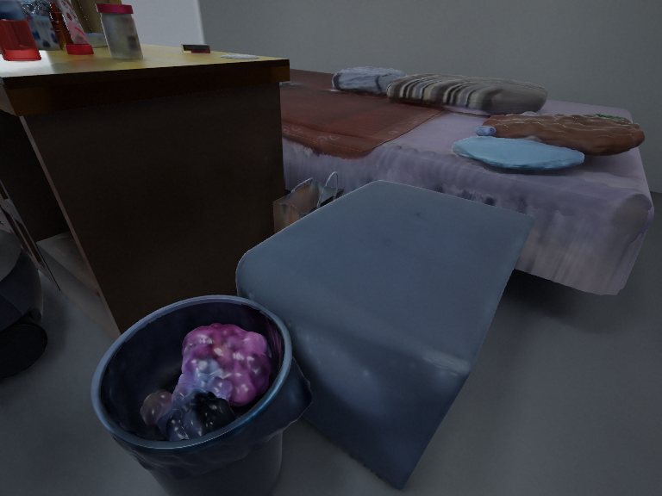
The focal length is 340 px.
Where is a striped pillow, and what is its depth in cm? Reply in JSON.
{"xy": [443, 92], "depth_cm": 144.1}
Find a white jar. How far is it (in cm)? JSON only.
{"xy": [124, 48], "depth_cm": 70.7}
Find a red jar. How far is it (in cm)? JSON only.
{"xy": [15, 39], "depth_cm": 61.4}
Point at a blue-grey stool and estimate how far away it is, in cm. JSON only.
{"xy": [421, 293], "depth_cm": 52.6}
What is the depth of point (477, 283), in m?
0.562
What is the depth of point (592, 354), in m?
0.920
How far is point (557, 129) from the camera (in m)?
0.924
